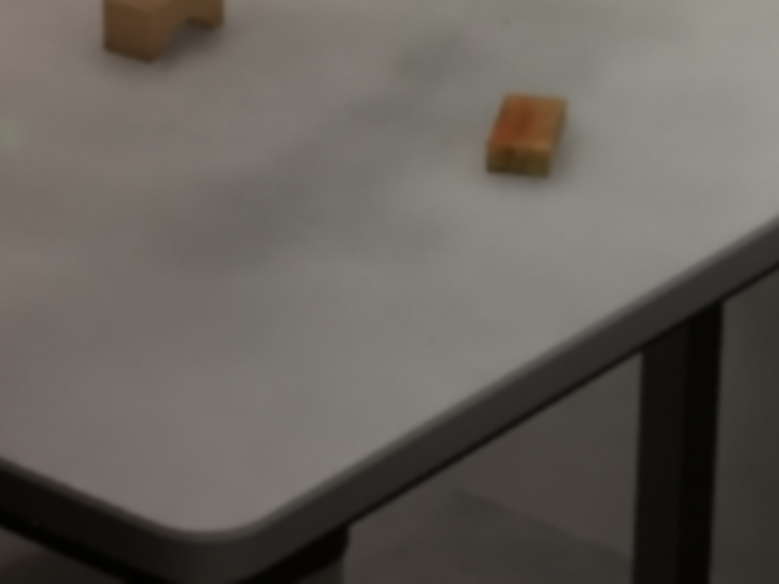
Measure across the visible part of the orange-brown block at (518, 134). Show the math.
True size ≈ 3.2 cm
Opposite edges: (491, 132), (560, 139)
Size in the image = √((560 − 491)² + (139 − 132)²) = 69 px
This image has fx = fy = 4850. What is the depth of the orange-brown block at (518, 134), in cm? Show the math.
Distance from the camera = focal length × true size ÷ size in the image = 4850 × 3.2 ÷ 69 = 224.9 cm
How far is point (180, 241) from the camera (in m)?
2.139
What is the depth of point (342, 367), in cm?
203.4
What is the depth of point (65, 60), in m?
2.315
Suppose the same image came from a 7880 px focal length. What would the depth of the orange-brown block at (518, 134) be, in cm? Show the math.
Distance from the camera = focal length × true size ÷ size in the image = 7880 × 3.2 ÷ 69 = 365.4 cm
